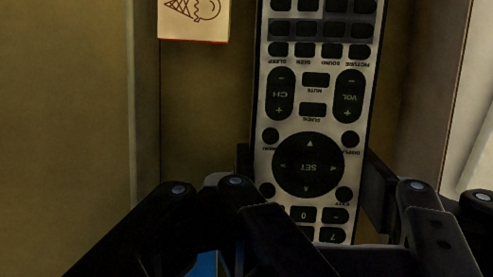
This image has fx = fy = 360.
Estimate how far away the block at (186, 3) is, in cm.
13.8
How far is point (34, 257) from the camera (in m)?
0.12
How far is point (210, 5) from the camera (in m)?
0.14
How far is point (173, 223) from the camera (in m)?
0.10
